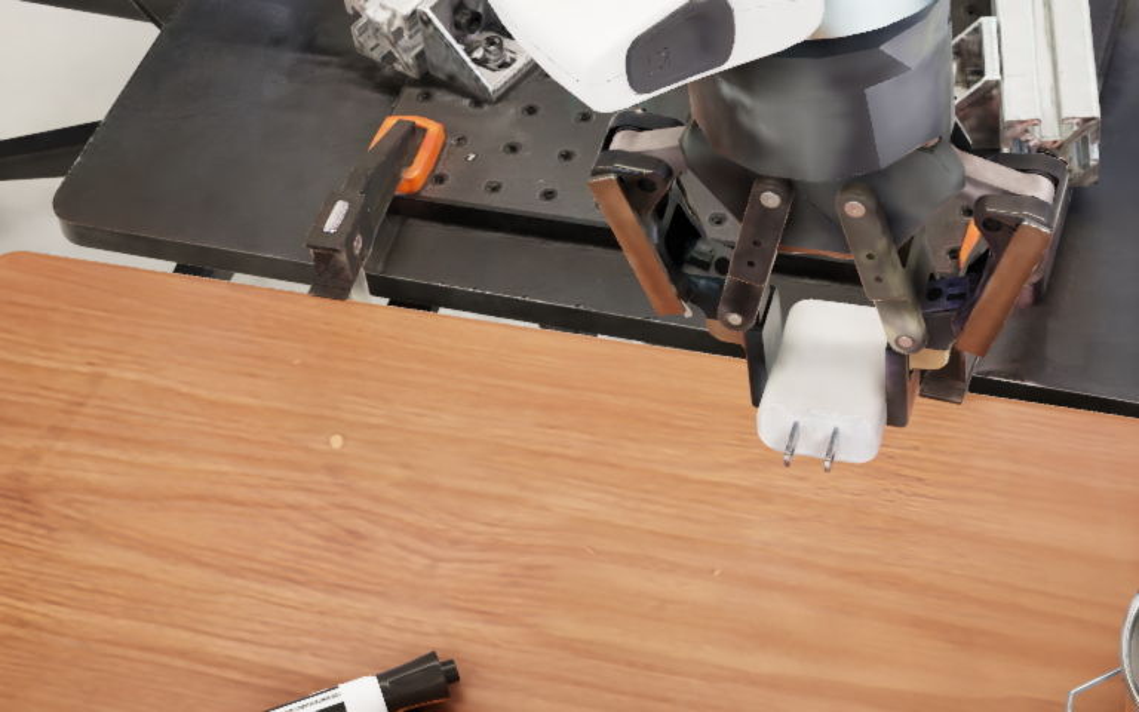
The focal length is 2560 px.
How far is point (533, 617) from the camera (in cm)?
94.7
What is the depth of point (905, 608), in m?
0.930
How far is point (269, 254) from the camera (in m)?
1.122
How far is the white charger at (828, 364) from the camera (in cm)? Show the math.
Actual size ≈ 5.2 cm
Edge pixels: (816, 458), (837, 302)
Size in the image = √((837 − 816)² + (458 − 302)²) = 157 px
Depth = focal length × actual size / size in the image = 2560 × 5.2 / 157 = 84.8 cm
